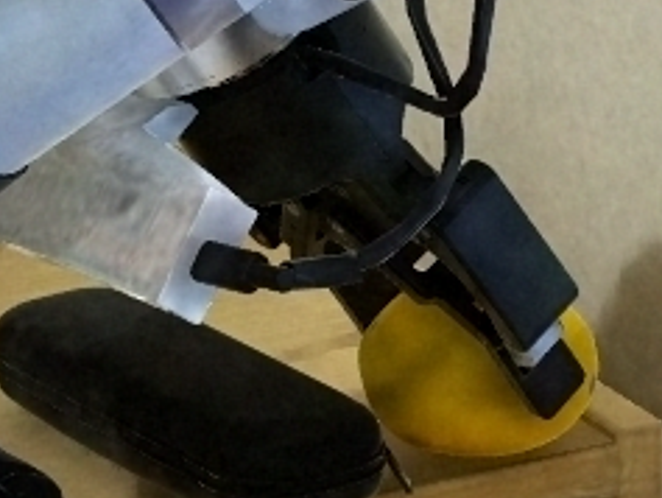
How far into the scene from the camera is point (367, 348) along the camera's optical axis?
1.248 meters

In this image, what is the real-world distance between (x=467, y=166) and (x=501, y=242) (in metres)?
0.025

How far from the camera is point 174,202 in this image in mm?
1092

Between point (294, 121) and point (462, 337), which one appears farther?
point (462, 337)

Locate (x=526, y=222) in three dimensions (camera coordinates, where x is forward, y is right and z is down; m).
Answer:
(1.160, 0.060, -0.008)

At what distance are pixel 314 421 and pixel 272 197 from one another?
0.078 meters

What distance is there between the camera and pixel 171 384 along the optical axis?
1227mm

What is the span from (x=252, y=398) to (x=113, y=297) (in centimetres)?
11.6

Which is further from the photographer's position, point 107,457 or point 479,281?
point 107,457

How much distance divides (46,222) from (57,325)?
0.511 ft

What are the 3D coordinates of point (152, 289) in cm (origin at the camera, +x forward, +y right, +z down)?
(108.4, -5.1, 1.2)

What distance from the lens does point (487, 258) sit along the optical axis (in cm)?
115.4

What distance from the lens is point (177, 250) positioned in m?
1.083

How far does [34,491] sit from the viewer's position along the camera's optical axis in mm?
1178

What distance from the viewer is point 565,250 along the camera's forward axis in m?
1.537

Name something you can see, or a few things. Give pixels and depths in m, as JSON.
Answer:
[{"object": "black glasses case", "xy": [252, 457], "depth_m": 1.183}]

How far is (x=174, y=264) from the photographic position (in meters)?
1.082
